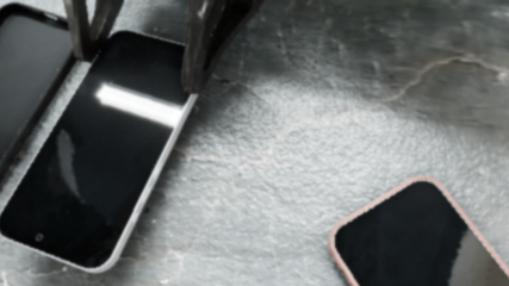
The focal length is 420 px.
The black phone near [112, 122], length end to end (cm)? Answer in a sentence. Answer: Judging from the image, the black phone near [112, 122] is about 14.6 cm long.
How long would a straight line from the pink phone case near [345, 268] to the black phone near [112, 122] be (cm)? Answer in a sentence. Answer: The distance separating the pink phone case near [345, 268] and the black phone near [112, 122] is roughly 15.8 cm.
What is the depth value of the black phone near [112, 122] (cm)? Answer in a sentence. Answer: The distance from the camera to the black phone near [112, 122] is 24.7 cm.
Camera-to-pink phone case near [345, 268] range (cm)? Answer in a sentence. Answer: From where the picture was taken, the pink phone case near [345, 268] is about 22.9 cm away.
